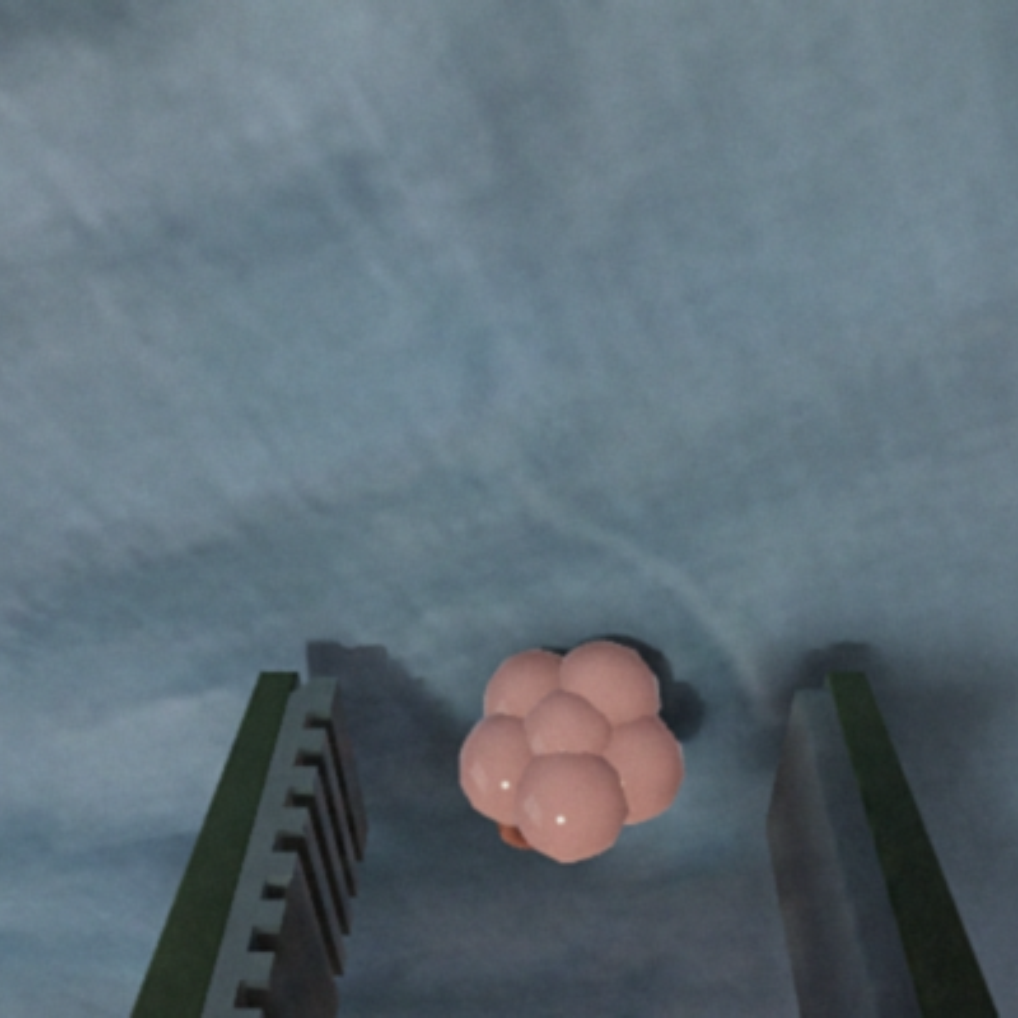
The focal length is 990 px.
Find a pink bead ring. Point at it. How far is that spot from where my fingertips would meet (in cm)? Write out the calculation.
Where the fingertips would meet: pixel (562, 758), depth: about 9.9 cm
Pink bead ring: pixel (545, 739), depth: about 9.0 cm
Forward = object depth - fingertip depth = 9.0 - 9.9 = -0.9 cm
Right of the fingertips: about -0.2 cm
Down from the fingertips: about -0.4 cm
Total distance = sqrt(forward^2 + right^2 + down^2) = sqrt((-0.9)^2 + (-0.2)^2 + (-0.4)^2) = 1.0 cm
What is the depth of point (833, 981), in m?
0.08
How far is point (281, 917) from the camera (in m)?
0.07
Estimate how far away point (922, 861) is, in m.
0.08
